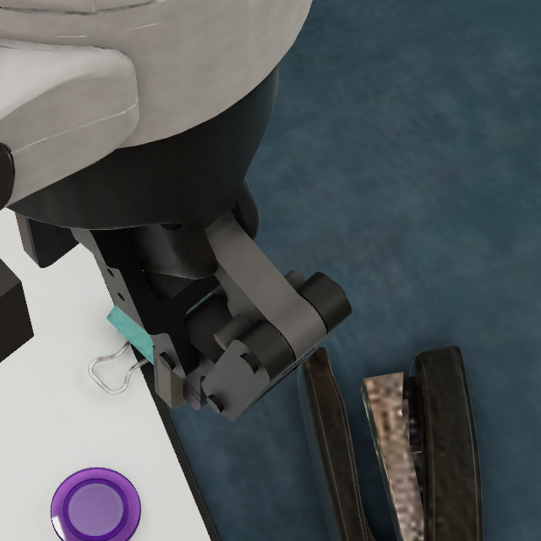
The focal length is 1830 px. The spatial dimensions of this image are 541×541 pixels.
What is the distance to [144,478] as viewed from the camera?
2.040 feet

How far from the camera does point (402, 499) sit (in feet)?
1.99

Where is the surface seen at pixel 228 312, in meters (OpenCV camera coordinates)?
(-0.010, 0.010, 0.447)

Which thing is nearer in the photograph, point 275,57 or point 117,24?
point 117,24

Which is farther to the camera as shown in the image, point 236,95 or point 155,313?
point 155,313

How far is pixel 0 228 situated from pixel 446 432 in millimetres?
178

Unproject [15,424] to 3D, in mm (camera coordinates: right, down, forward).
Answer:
(-87, 53, 628)

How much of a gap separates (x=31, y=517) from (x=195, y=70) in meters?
0.33

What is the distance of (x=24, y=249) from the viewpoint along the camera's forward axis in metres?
0.50

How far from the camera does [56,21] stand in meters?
0.29

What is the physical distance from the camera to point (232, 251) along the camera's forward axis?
0.39 meters

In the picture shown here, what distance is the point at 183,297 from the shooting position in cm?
43.0

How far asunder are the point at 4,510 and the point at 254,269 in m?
0.25

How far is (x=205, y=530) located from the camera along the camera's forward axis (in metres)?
0.61

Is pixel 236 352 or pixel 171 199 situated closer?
pixel 171 199

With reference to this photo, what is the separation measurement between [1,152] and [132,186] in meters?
0.06

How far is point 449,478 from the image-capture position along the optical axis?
0.60 m
